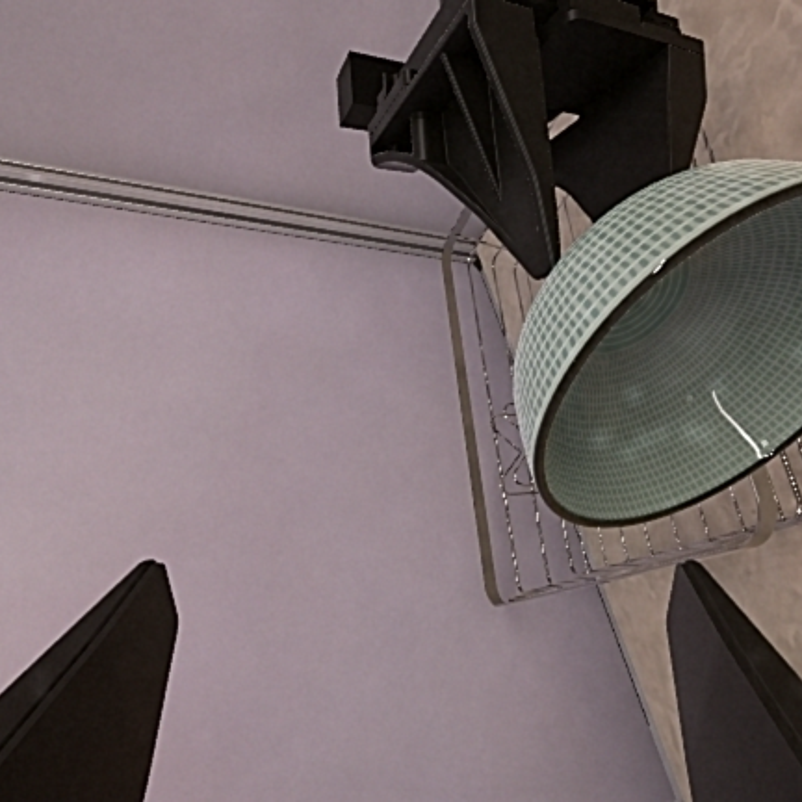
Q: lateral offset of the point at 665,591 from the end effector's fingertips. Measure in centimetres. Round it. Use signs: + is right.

+18

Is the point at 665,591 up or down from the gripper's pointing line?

down

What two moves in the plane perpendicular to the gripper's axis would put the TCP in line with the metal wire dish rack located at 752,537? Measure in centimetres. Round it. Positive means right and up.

+14, -10

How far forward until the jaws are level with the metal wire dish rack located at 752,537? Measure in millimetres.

153

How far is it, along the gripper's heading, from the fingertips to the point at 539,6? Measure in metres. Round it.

0.15

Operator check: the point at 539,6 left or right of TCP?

right

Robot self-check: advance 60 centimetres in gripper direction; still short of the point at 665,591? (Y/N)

N

